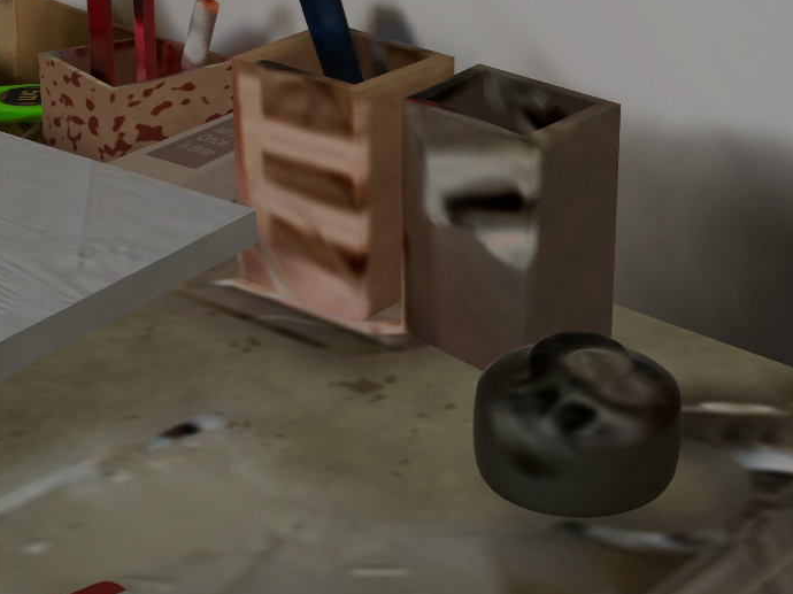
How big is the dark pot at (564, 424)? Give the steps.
Actual span ≈ 9.0 cm
Opposite edges: (472, 425), (682, 425)
Apparent span = 682 − 472 = 210 px
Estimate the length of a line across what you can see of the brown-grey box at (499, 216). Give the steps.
Actual span ≈ 10.6 cm
Opposite edges: (402, 216), (615, 217)
Apparent span = √((615 − 402)² + (217 − 216)²) = 213 px
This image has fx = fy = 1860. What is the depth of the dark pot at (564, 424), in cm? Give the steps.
Depth = focal length × actual span ÷ apparent span = 1860 × 9.0 ÷ 210 = 79.7 cm
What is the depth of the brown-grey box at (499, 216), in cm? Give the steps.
Depth = focal length × actual span ÷ apparent span = 1860 × 10.6 ÷ 213 = 92.6 cm
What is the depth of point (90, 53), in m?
1.091
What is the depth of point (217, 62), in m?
1.091
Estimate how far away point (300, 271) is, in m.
0.980
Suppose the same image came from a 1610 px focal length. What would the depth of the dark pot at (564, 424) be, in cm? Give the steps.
Depth = focal length × actual span ÷ apparent span = 1610 × 9.0 ÷ 210 = 69.0 cm
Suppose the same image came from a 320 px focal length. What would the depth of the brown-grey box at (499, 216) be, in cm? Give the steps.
Depth = focal length × actual span ÷ apparent span = 320 × 10.6 ÷ 213 = 15.9 cm
